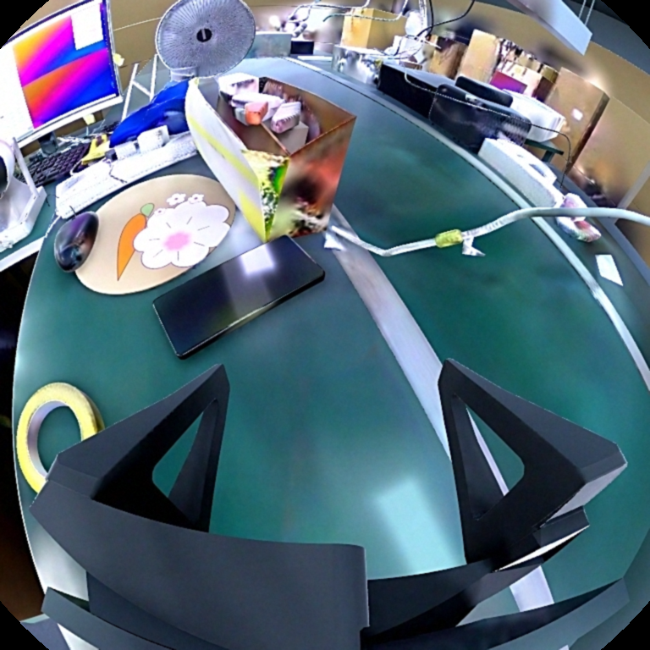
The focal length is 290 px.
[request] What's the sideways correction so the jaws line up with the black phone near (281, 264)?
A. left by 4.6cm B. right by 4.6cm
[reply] A
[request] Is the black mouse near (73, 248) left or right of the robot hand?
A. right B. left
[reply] B
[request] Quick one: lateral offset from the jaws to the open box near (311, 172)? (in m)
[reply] Left by 0.016m.
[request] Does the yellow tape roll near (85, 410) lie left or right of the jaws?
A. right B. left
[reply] B
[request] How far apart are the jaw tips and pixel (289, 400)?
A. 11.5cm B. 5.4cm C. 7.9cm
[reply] A
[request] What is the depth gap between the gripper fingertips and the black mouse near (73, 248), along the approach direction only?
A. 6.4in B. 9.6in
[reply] A
